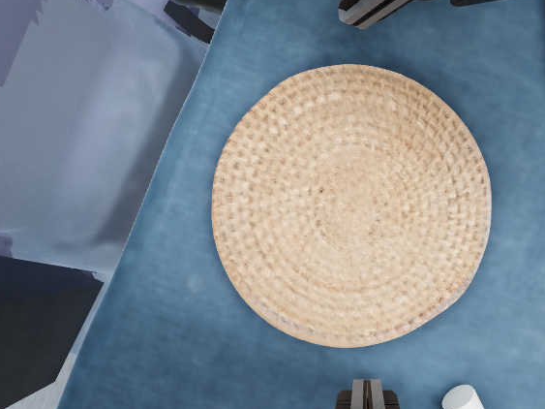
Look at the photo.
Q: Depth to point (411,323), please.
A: roughly 21 centimeters
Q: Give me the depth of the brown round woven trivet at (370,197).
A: roughly 23 centimeters
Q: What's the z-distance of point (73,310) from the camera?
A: roughly 56 centimeters
